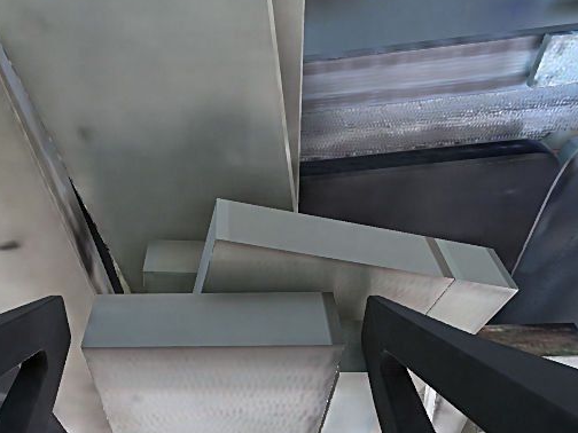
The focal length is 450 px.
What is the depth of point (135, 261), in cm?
15.0
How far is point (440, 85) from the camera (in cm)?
17.4
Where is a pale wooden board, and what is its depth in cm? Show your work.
Position in the image: (249, 427)
Endpoints: (106, 416), (322, 416)
Size in the image = 322 - 106 = 216 px
True size ≈ 6.1 cm
Depth = focal length * true size / size in the image = 450 * 6.1 / 216 = 12.7 cm
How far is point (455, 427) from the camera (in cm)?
24.1
